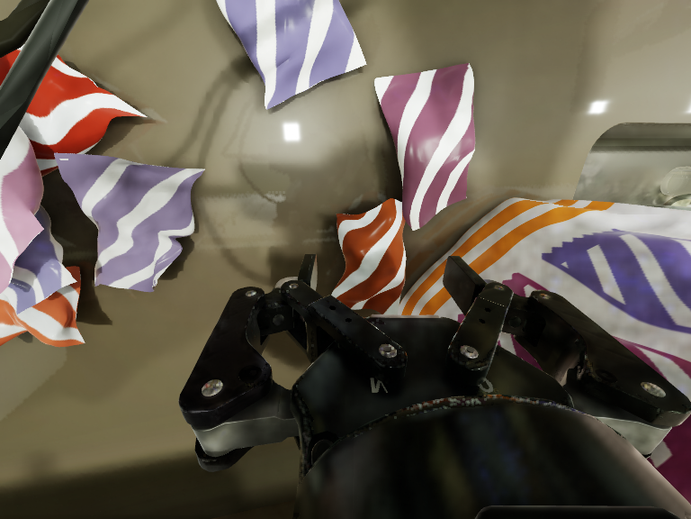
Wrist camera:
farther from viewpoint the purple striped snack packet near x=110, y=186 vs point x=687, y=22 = point x=687, y=22
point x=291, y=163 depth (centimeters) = 19.7
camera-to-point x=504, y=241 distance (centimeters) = 20.8
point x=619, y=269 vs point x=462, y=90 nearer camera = point x=619, y=269
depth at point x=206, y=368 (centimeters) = 7.2
